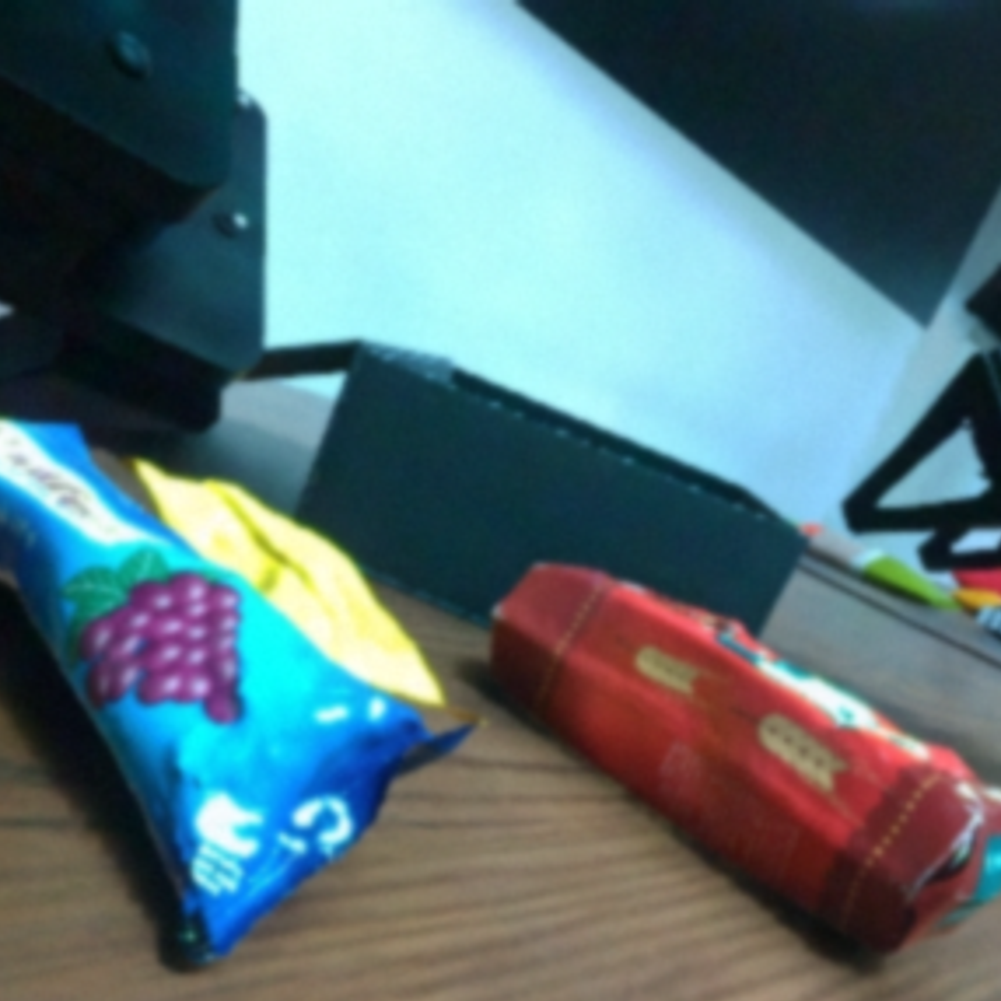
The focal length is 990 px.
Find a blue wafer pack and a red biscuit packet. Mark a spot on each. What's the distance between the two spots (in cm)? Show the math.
Blue wafer pack: at (253, 701), depth ≈ 15.6 cm
Red biscuit packet: at (796, 785), depth ≈ 24.2 cm
Difference across the image ≈ 11.9 cm
Depth difference = 24.2 − 15.6 = 8.6 cm
Distance = √(difference across the image² + depth difference²) = √(11.9² + 8.6²) = 14.7 cm
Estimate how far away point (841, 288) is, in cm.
144.6
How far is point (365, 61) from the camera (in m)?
0.848
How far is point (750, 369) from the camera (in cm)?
139.8
